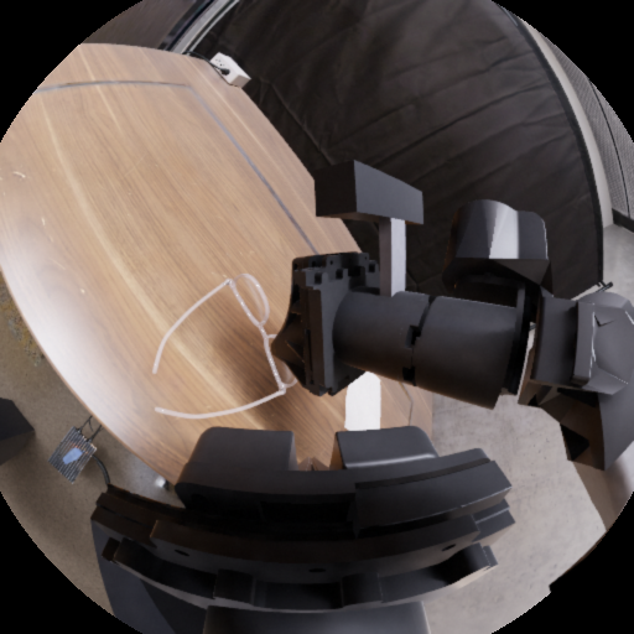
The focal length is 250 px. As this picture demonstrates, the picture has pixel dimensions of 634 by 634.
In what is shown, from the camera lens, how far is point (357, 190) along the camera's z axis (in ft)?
0.33

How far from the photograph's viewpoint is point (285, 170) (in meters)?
0.54

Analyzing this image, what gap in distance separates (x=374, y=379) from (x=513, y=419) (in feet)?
1.85

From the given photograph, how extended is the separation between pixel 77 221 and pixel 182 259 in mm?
137

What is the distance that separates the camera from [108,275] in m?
0.18

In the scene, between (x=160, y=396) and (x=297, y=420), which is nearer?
(x=160, y=396)

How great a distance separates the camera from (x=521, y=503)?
37.2 cm

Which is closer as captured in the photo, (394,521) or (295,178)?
(394,521)

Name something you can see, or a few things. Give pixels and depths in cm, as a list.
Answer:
- clear glasses [282,374]: 26.6 cm
- white power strip box [223,62]: 42.4 cm

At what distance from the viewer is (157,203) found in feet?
0.80

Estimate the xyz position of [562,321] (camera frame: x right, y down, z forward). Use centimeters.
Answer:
(9.6, 0.2, 6.4)

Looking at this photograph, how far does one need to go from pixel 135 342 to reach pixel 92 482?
3.083 feet

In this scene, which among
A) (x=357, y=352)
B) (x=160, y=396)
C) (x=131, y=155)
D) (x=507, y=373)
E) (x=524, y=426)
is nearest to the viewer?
(x=507, y=373)

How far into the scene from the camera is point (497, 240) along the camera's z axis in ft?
0.36

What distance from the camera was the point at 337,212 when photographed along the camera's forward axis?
11.0 centimetres

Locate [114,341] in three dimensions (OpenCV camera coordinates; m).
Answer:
(-0.182, 0.022, 0.172)

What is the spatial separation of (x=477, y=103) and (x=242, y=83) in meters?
0.68

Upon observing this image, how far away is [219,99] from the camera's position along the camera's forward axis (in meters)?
0.42
